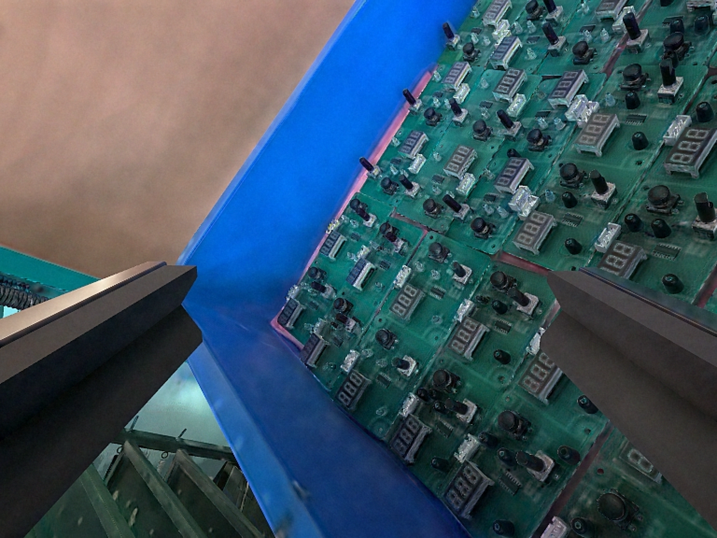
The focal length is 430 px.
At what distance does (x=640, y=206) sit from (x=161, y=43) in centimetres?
36.9

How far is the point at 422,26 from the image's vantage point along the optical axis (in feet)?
1.248

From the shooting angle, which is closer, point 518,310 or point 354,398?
point 518,310

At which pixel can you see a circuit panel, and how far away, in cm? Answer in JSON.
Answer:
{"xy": [476, 128], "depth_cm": 32.0}

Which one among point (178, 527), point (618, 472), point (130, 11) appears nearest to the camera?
point (618, 472)

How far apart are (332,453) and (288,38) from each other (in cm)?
38.8

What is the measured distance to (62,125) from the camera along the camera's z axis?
33.2 cm

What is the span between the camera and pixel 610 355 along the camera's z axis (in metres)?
0.081

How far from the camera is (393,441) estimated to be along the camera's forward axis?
26.0 cm

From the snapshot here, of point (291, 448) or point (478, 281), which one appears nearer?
point (291, 448)

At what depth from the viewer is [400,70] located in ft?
1.258

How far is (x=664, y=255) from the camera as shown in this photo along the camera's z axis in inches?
8.26

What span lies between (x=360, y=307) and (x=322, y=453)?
0.132 metres

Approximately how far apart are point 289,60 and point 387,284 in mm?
270

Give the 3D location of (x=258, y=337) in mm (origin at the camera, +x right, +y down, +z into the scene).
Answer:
(-81, 55, 346)

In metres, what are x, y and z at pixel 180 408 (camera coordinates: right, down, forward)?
(-0.708, 0.555, 1.710)

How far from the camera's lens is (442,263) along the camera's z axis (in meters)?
0.298

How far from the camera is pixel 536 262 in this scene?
254 mm
